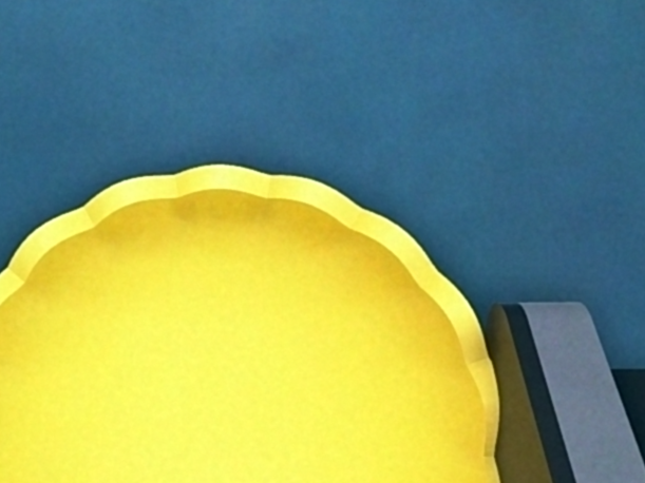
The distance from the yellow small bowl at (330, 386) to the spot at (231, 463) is 12 mm.
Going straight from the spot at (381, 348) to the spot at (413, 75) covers 30 mm.
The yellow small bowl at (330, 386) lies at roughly 104 mm from the camera.
